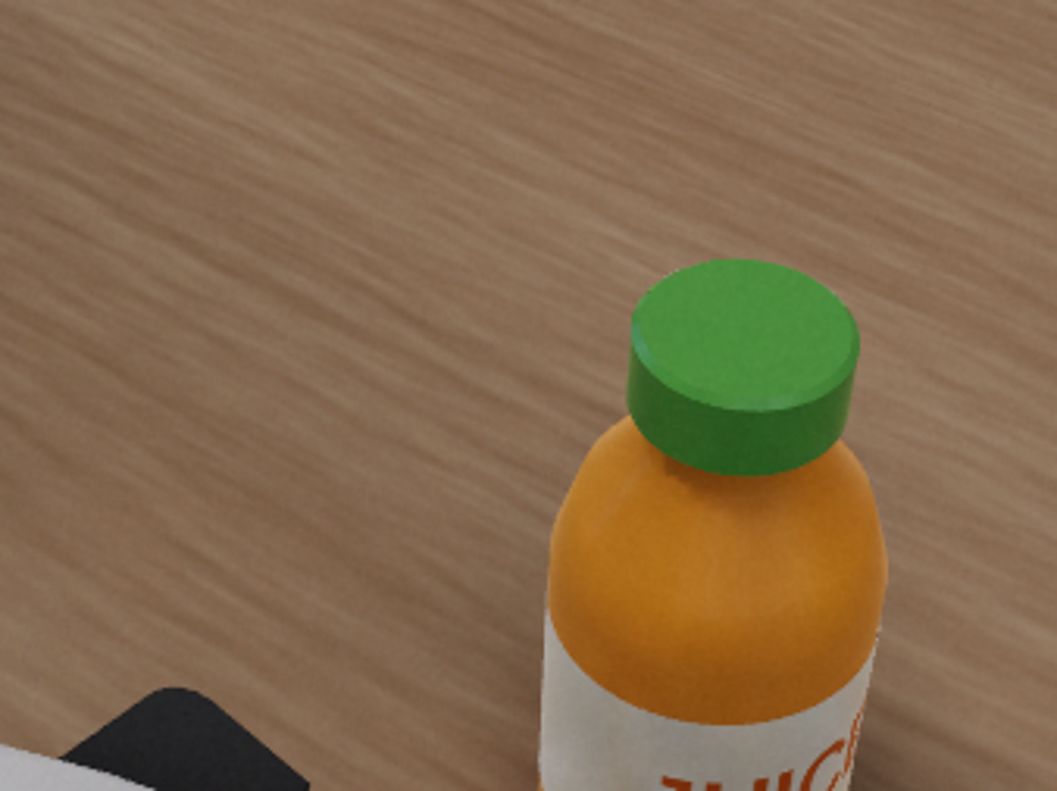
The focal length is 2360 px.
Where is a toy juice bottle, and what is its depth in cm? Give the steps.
Pixel: (655, 542)
Opposite edges: (547, 591), (881, 615)
Size in the image = √((881 - 547)² + (615 - 591)²) = 335 px
True size ≈ 4.1 cm
Depth = focal length × true size / size in the image = 2360 × 4.1 / 335 = 28.9 cm
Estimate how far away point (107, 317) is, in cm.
41.0
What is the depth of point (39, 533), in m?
0.37
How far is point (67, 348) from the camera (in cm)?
40.4
